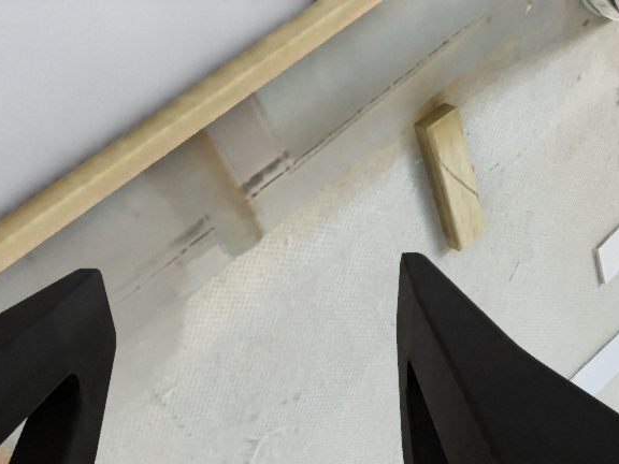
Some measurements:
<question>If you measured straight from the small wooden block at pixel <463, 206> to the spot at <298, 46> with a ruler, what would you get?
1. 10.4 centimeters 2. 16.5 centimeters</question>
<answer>1</answer>
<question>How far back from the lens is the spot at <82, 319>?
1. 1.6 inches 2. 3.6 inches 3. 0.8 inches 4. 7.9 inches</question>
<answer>2</answer>
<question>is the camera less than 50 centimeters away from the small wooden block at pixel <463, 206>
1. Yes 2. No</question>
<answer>1</answer>
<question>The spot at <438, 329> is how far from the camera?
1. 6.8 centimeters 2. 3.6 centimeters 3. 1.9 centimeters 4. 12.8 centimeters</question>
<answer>1</answer>
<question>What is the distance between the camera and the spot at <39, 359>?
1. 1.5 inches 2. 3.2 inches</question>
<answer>2</answer>
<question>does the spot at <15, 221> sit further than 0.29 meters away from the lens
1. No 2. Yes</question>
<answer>1</answer>
